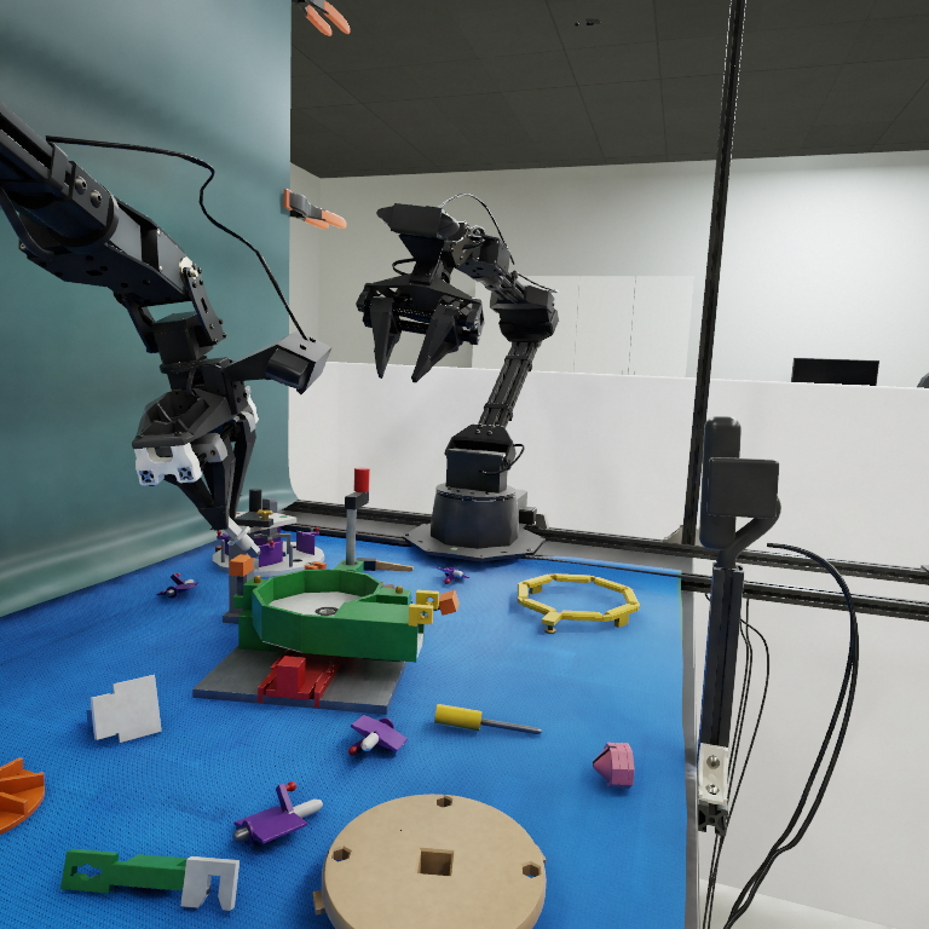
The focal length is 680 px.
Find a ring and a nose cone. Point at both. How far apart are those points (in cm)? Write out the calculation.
Ring: at (624, 611), depth: about 76.4 cm
Nose cone: at (621, 760), depth: about 46.0 cm
Gap across the image: about 8.2 cm
Depth gap = 76.4 - 46.0 = 30.4 cm
Straight-line distance = sqrt(gap across the image^2 + depth gap^2) = sqrt(8.2^2 + 30.4^2) = 31.5 cm
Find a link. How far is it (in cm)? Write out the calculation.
Location: (154, 867)
Edges: (63, 870), (236, 885)
Size in the image = sqrt((236 - 63)^2 + (885 - 870)^2) = 174 px
Actual size: about 9.5 cm
Distance = focal length * actual size / size in the image = 680 * 9.5 / 174 = 37.1 cm
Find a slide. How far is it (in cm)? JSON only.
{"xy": [300, 679], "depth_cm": 55.8}
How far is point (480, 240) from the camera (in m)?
0.857
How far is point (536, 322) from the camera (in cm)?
115.5
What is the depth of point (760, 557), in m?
1.042
